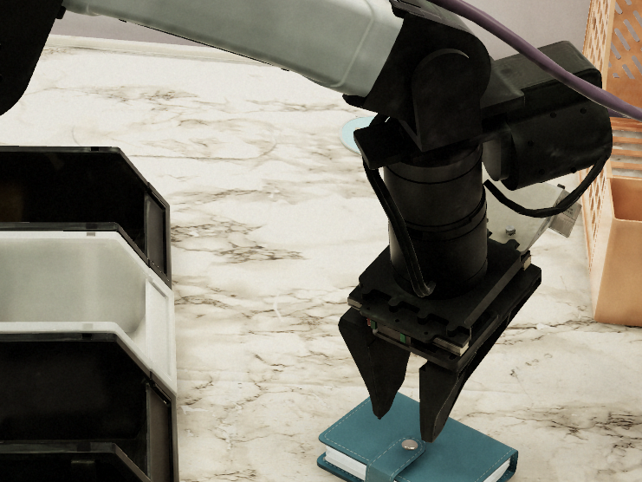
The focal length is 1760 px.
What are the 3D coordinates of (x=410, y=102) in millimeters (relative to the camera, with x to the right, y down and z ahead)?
(47, -73, 929)

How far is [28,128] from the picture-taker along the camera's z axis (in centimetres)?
149.8

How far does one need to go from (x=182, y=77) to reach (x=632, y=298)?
51.0 cm

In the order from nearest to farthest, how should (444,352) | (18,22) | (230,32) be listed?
(18,22) < (230,32) < (444,352)

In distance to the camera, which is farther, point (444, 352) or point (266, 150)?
point (266, 150)

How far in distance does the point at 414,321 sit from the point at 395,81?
0.170 meters

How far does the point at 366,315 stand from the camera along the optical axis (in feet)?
3.401

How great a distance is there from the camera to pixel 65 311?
123.3 cm

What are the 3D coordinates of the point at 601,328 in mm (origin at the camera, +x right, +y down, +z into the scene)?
(207, 64, 1292)

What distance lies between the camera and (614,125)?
1.559 meters

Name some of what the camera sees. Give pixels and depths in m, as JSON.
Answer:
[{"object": "blue card holder", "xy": [383, 468], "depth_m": 1.097}]

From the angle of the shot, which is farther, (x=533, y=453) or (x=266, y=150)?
(x=266, y=150)

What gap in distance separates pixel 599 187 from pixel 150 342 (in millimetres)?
394

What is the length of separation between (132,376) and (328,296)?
0.757 feet

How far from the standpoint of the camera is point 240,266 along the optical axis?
1.334 meters

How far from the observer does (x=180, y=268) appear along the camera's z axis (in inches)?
52.26

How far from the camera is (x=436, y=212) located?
3.225ft

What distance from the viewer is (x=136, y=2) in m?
0.853
